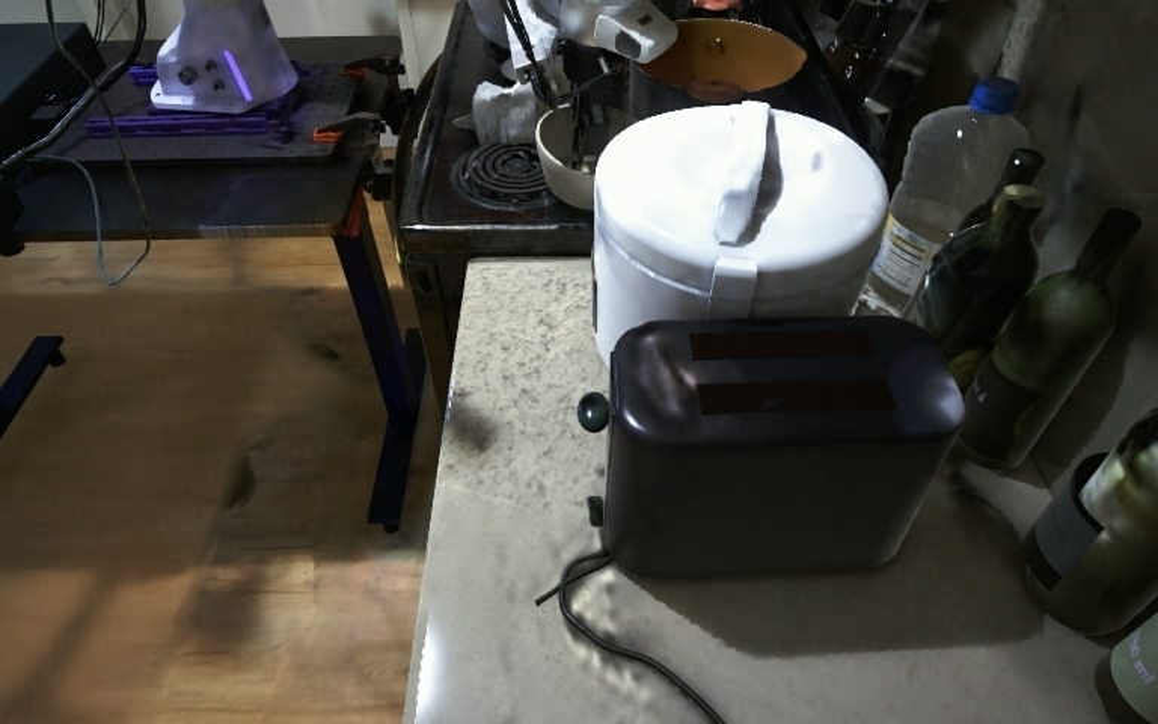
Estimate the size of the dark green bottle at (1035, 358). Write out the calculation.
Physical size: about 27.5 cm
Endpoints: (966, 459), (1135, 215)
Size in pixels = sqrt((1135 - 966)^2 + (459 - 215)^2) = 297 px
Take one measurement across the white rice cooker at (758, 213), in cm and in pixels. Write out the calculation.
Physical size: about 26.9 cm
Endpoints: (591, 250), (886, 186)
Size in pixels = sqrt((886 - 591)^2 + (250 - 186)^2) = 302 px
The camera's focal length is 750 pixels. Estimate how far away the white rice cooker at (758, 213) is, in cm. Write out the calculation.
Distance = focal length * physical size / size in pixels = 750 * 26.9 / 302 = 66.8 cm
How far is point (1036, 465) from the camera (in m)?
0.74
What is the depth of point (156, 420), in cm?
191.9
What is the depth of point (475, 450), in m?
0.77
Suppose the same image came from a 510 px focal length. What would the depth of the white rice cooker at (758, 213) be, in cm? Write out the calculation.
Distance = focal length * physical size / size in pixels = 510 * 26.9 / 302 = 45.4 cm
